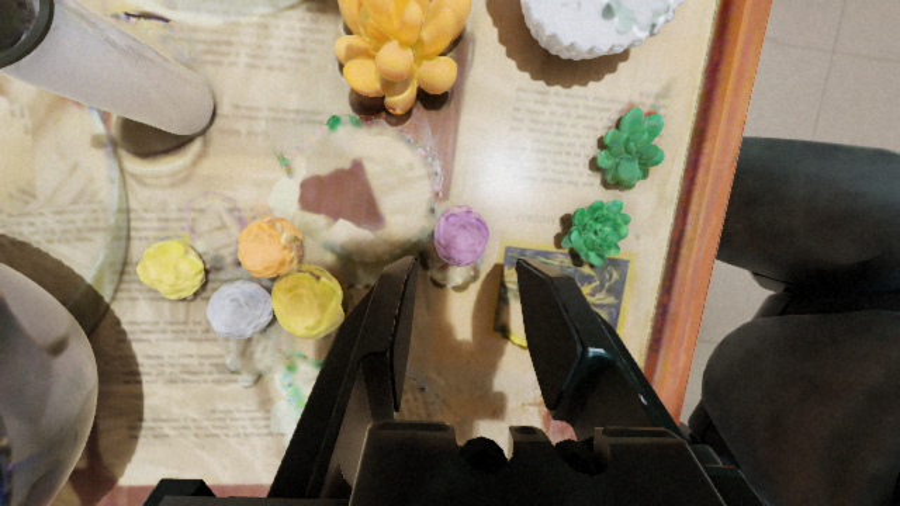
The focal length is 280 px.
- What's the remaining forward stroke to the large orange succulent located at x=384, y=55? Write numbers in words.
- Thirty-five millimetres
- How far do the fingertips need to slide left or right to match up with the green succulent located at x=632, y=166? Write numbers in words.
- Seventy-one millimetres to the right
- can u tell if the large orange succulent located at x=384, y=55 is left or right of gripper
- Left
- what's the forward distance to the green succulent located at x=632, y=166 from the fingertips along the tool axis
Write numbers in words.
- Thirty-two millimetres
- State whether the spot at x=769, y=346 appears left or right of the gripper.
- Right
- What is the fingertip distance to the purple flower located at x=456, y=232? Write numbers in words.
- Sixteen millimetres
